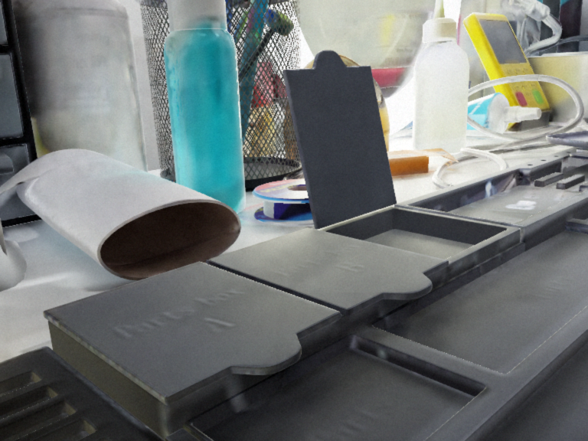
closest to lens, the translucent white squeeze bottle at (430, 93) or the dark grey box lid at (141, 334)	dark grey box lid
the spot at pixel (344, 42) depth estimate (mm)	460
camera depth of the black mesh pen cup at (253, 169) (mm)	342
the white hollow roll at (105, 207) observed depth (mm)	174
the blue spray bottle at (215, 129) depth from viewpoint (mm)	228
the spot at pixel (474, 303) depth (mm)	141
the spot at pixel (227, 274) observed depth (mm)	141
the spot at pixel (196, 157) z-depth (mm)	230
